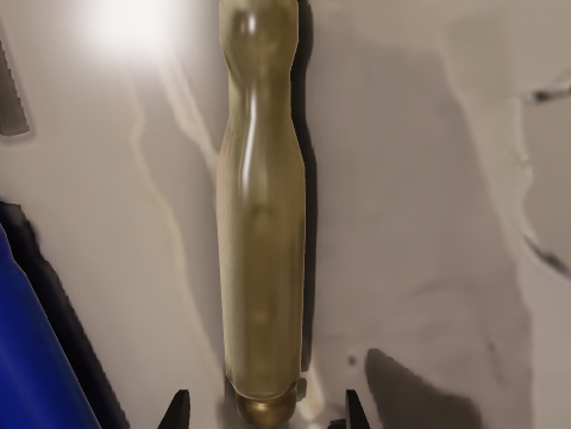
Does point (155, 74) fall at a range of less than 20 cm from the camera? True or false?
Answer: True.
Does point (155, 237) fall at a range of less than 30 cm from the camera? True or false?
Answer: True.
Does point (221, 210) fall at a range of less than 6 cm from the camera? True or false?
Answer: False.
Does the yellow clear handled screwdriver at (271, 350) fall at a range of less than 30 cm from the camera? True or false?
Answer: True.
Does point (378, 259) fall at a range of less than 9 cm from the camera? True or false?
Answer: False.
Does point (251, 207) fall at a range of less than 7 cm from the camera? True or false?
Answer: False.
